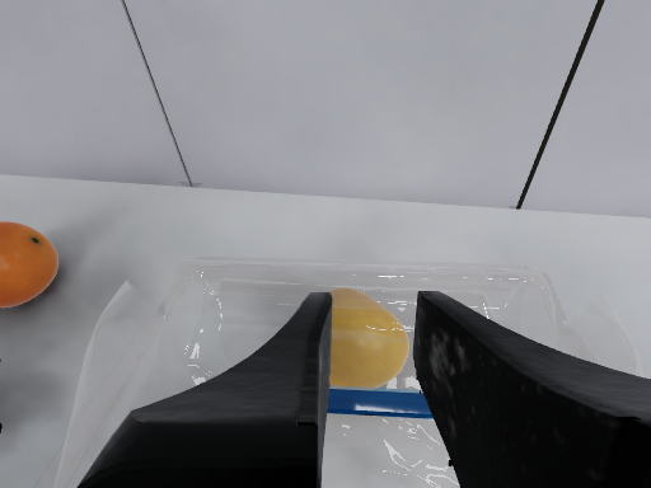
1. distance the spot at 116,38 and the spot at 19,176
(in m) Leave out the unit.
0.292
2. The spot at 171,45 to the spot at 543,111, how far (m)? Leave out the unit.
0.360
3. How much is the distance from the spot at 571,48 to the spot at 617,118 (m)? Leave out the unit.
0.083
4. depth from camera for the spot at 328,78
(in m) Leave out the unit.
0.351
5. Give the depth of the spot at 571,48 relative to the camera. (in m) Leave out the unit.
0.297
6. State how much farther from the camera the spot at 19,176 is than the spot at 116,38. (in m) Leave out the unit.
0.153
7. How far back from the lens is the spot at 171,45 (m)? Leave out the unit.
0.362
